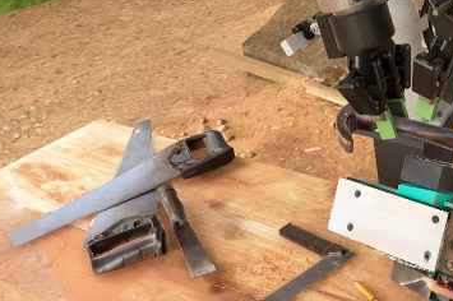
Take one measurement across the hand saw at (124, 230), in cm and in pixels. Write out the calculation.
Physical size ~ 13.0 cm
Edge pixels: (81, 244), (159, 220)
Apparent size = sqrt((159 - 81)**2 + (244 - 220)**2) = 82 px
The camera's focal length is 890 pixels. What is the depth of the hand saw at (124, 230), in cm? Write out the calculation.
Depth = focal length * physical size / apparent size = 890 * 13.0 / 82 = 141.1 cm
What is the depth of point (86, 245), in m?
1.400
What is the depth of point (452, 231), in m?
1.126
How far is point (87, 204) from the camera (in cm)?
154.4
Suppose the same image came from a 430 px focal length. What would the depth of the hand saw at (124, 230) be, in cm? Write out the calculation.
Depth = focal length * physical size / apparent size = 430 * 13.0 / 82 = 68.2 cm
